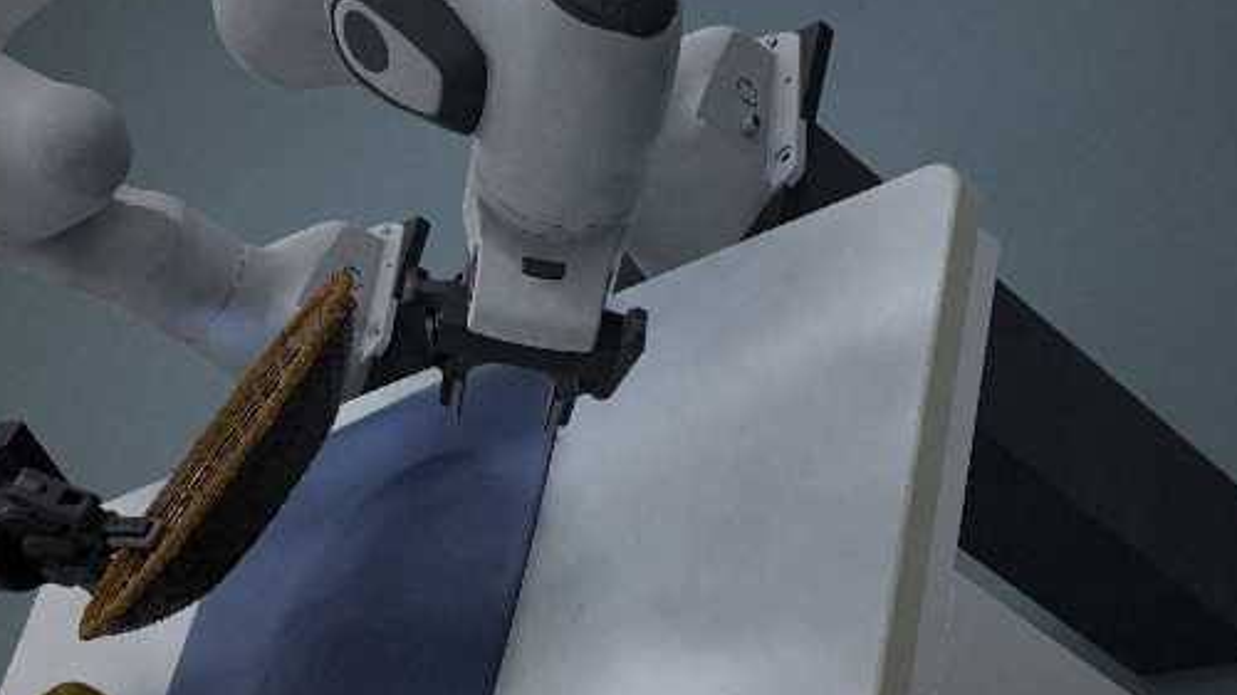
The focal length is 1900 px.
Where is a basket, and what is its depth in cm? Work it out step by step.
Position in the image: (204, 550)
Edges: (125, 633), (353, 313)
Size in the image = sqrt((353 - 125)^2 + (633 - 313)^2) = 393 px
Physical size ≈ 24.0 cm
Distance from the camera = focal length * physical size / size in the image = 1900 * 24.0 / 393 = 116.0 cm
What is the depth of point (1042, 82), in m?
2.36
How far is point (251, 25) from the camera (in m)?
1.25
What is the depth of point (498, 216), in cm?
93.1
